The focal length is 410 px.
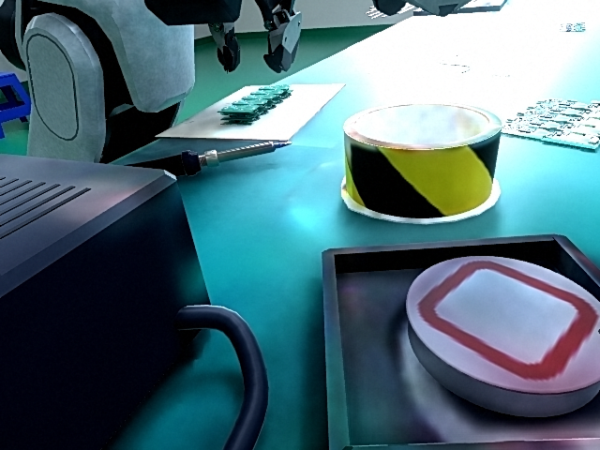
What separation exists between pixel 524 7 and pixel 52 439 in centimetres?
136.9

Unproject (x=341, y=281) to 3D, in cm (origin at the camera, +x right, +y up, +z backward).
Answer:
(1.8, -2.5, -17.7)

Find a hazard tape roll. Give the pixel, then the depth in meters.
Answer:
(390, 181), 0.216 meters

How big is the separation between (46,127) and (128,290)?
0.672 m

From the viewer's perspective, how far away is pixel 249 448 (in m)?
0.115

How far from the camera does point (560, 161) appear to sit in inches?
10.57

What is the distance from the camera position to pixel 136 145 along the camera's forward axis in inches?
35.47

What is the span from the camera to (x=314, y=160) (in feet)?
1.020

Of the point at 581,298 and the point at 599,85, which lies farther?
the point at 599,85

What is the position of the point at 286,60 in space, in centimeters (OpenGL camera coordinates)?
(-1.4, 16.6, -41.2)

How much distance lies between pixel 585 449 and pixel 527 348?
30 millimetres

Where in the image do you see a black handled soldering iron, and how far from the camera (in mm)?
[184,166], 296 mm

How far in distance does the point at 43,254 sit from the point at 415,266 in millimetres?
139

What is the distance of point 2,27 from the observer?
0.671m

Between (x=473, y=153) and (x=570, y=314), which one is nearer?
(x=570, y=314)

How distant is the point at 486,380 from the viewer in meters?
0.113

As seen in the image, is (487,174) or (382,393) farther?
(487,174)

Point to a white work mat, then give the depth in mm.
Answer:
(303, 109), 431 mm

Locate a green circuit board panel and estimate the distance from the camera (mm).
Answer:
(259,101), 421 mm

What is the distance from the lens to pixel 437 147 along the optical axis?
0.658 ft

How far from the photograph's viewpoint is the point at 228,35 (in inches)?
16.69
